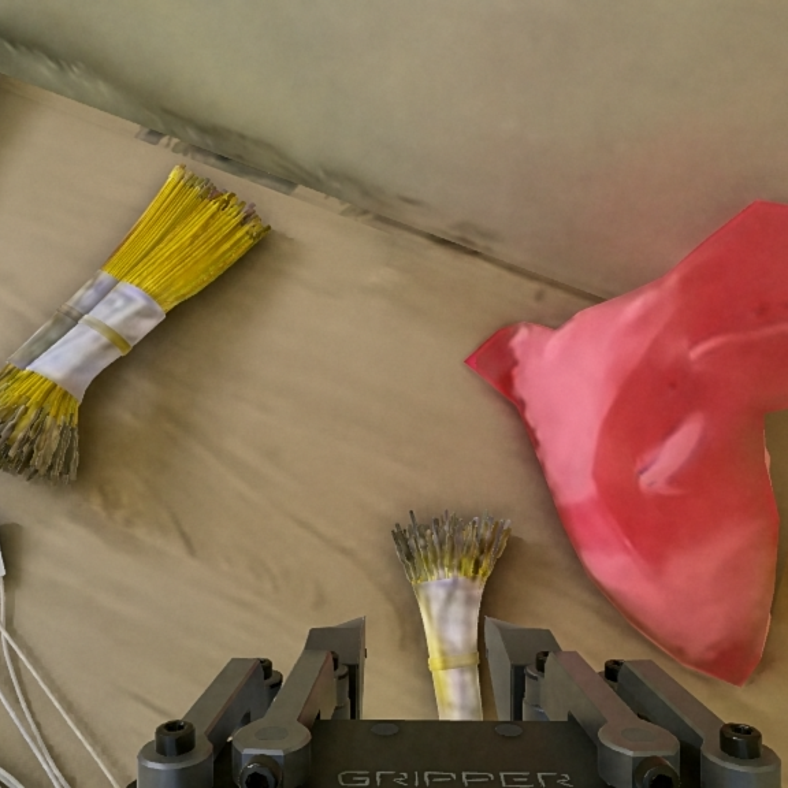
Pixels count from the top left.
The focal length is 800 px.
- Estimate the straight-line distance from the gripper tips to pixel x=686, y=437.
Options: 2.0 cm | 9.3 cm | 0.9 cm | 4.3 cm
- 9.3 cm
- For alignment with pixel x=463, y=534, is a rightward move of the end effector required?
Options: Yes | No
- Yes
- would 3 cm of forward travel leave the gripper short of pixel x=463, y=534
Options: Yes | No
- Yes
